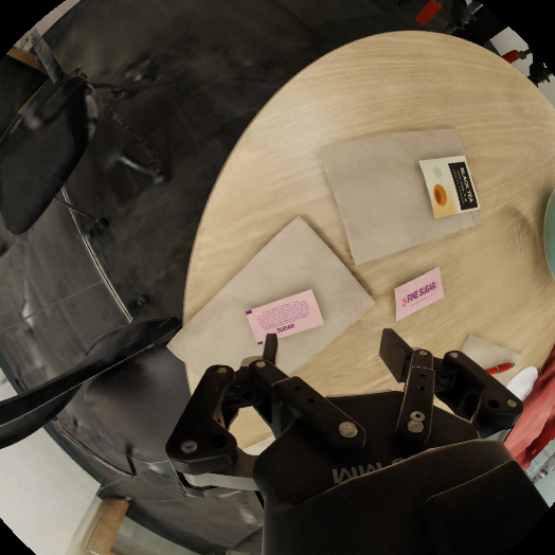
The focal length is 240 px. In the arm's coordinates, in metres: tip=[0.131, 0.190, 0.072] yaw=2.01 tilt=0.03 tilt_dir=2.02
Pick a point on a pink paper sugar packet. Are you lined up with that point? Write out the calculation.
Pink paper sugar packet: pixel (305, 312)
Going straight down, the gripper lands at: (318, 316)
Error right in the image ~ -0.012 m
Error up in the image ~ 0.003 m
Image right, in the arm's axes = (cos(yaw), sin(yaw)) = (cos(2.01), sin(2.01)) = (-0.425, 0.905)
Image up, in the arm's axes = (-sin(yaw), cos(yaw)) = (-0.905, -0.425)
Move = error right * image right + error up * image up = -0.012 * (-0.425, 0.905) + 0.003 * (-0.905, -0.425) = (0.002, -0.012) m
Goal = tip + move = (0.131, 0.190) + (0.002, -0.012) = (0.133, 0.178) m
Distance to move = sqrt(0.002**2 + (-0.012)**2) = 0.012 m
Lined up (within 0.02 m)? 0.012 < 0.02, so yes
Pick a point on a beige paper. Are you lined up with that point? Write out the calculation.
Beige paper: pixel (385, 181)
Going straight down, the gripper lands at: (318, 316)
Error right in the image ~ 0.062 m
Error up in the image ~ 0.118 m
Image right, in the arm's axes = (cos(yaw), sin(yaw)) = (cos(2.01), sin(2.01)) = (-0.425, 0.905)
Image up, in the arm's axes = (-sin(yaw), cos(yaw)) = (-0.905, -0.425)
Move = error right * image right + error up * image up = 0.062 * (-0.425, 0.905) + 0.118 * (-0.905, -0.425) = (-0.133, 0.006) m
Goal = tip + move = (0.131, 0.190) + (-0.133, 0.006) = (-0.002, 0.196) m
Distance to move = sqrt((-0.133)**2 + 0.006**2) = 0.133 m
Lined up (within 0.02 m)? 0.133 >= 0.02, so no
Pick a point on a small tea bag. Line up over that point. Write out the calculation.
Small tea bag: pixel (451, 182)
Going straight down, the gripper lands at: (318, 316)
Error right in the image ~ 0.136 m
Error up in the image ~ 0.125 m
Image right, in the arm's axes = (cos(yaw), sin(yaw)) = (cos(2.01), sin(2.01)) = (-0.425, 0.905)
Image up, in the arm's axes = (-sin(yaw), cos(yaw)) = (-0.905, -0.425)
Move = error right * image right + error up * image up = 0.136 * (-0.425, 0.905) + 0.125 * (-0.905, -0.425) = (-0.171, 0.070) m
Goal = tip + move = (0.131, 0.190) + (-0.171, 0.070) = (-0.040, 0.260) m
Distance to move = sqrt((-0.171)**2 + 0.070**2) = 0.185 m
Lined up before the move (within 0.02 m)? 0.185 >= 0.02, so no
